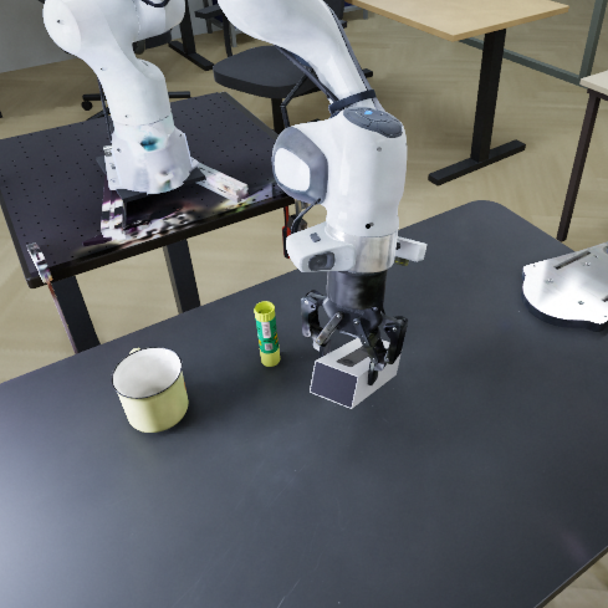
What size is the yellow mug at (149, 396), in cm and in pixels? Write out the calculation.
Real span: about 12.1 cm
Edges: (143, 348), (155, 432)
Span in pixels = sqrt((155 - 143)^2 + (432 - 348)^2) = 85 px
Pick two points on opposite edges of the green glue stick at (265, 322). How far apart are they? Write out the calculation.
Real span: about 8.5 cm
Edges: (263, 302), (269, 354)
Span in pixels = sqrt((269 - 263)^2 + (354 - 302)^2) = 52 px
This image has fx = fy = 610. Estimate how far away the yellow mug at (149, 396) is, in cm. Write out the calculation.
Distance from the camera = focal length * real span / span in pixels = 610 * 12.1 / 85 = 86.8 cm
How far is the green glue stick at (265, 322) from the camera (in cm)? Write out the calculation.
Distance from the camera = focal length * real span / span in pixels = 610 * 8.5 / 52 = 99.7 cm
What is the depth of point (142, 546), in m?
0.739
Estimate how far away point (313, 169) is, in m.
0.695
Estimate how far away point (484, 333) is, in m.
1.039
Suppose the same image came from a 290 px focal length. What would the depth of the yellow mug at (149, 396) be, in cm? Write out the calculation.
Distance from the camera = focal length * real span / span in pixels = 290 * 12.1 / 85 = 41.3 cm
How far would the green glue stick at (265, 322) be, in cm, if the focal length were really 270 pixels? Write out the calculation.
Distance from the camera = focal length * real span / span in pixels = 270 * 8.5 / 52 = 44.1 cm
